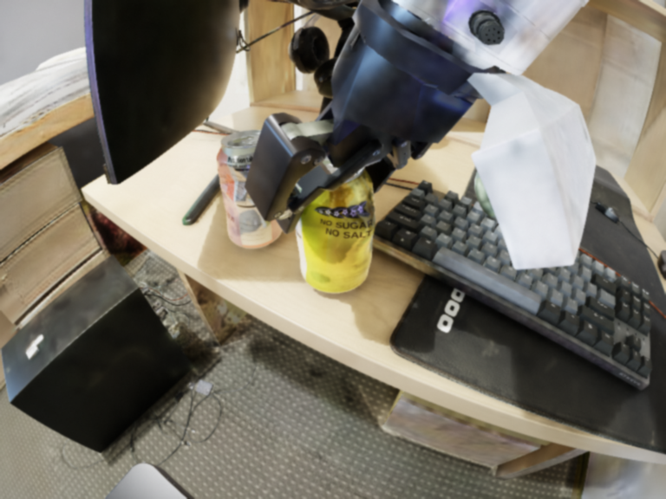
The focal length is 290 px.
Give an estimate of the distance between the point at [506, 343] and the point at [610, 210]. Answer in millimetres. Looks like 447mm.
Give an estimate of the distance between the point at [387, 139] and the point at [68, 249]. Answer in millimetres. Looks like 1375mm.
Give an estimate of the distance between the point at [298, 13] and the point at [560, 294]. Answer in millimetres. Looks like 1151mm.
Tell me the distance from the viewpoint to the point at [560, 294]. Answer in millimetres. It's roughly 225mm from the lens.
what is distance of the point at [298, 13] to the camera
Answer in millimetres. The point at [298, 13] sits about 828mm away.
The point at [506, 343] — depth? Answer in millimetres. About 221mm from the camera.
